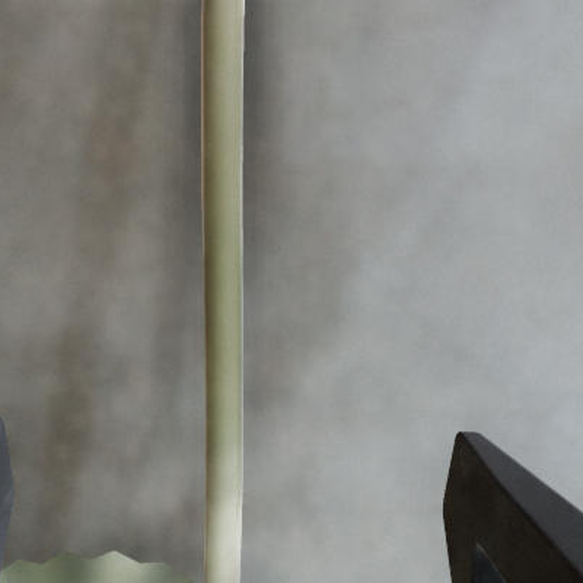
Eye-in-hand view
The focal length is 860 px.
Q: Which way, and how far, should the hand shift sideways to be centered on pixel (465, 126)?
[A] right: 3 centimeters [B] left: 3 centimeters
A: [A]
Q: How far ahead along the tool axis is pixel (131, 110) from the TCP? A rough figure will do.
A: 3 centimeters.
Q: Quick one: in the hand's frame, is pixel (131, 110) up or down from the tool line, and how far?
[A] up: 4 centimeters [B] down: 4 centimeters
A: [A]
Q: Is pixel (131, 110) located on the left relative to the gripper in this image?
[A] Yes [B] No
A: [A]
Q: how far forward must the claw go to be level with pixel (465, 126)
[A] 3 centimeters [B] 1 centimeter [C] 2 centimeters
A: [A]
